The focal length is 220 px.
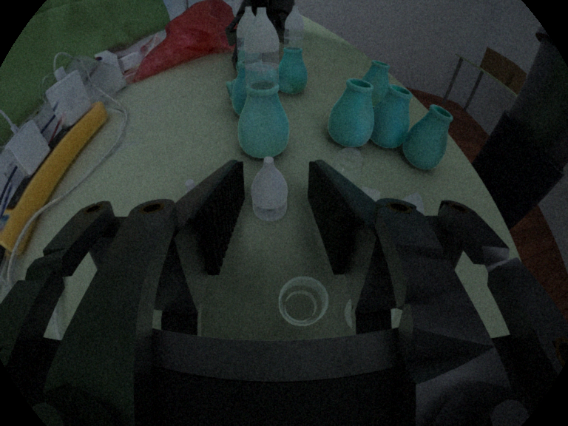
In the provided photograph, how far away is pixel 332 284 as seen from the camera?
0.10m

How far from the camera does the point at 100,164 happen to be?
154 millimetres

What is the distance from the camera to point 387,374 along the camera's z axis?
16 millimetres

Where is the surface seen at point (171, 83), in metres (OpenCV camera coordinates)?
(-0.165, -0.190, 0.255)

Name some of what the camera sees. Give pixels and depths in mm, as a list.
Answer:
- red bag [194,38]: 288 mm
- white charger [72,92]: 139 mm
- yellow power strip [44,180]: 121 mm
- teal bulb [268,121]: 128 mm
- teal pear-shaped container [354,117]: 142 mm

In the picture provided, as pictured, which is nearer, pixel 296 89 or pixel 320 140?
pixel 320 140

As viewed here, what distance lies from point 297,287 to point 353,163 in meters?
0.10

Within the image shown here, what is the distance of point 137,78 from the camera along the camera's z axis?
0.28 metres

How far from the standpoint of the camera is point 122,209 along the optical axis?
12.6 centimetres

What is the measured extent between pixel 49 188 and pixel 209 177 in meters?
0.21

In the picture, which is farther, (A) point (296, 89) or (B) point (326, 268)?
(A) point (296, 89)

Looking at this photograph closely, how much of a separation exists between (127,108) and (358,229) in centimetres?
31.7

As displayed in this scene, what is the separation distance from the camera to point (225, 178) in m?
0.08

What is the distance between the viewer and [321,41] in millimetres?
453

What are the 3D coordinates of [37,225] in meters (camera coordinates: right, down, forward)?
(-0.230, 0.012, 0.111)

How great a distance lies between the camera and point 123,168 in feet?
0.49

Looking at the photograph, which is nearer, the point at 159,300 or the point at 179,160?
the point at 159,300

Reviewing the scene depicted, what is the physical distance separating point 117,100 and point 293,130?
0.29 meters
